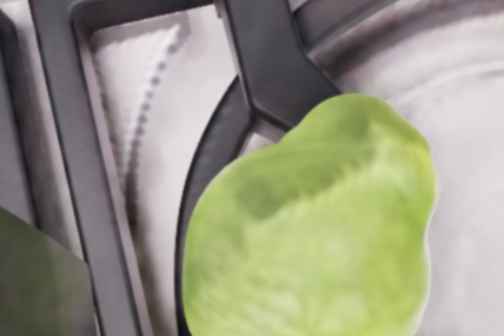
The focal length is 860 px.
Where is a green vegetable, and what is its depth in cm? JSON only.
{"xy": [318, 301], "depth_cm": 9.0}
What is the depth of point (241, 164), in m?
0.099
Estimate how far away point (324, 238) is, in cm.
9.1
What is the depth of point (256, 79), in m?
0.125
